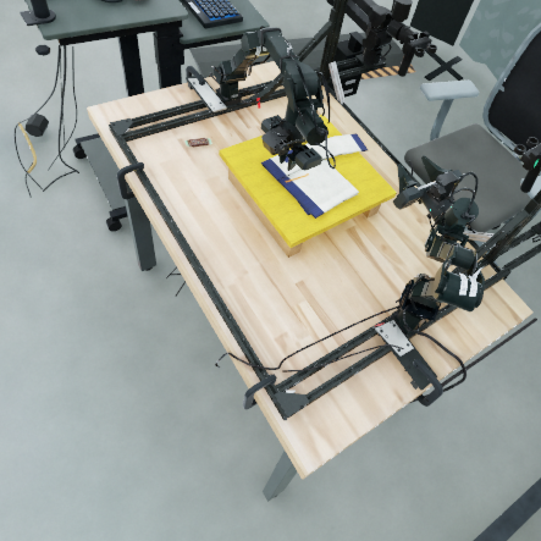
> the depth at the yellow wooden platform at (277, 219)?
126 centimeters
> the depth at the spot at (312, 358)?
119 centimeters
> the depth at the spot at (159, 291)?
222 centimeters
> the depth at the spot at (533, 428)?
205 centimeters
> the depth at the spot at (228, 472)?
187 centimeters
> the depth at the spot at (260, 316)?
123 centimeters
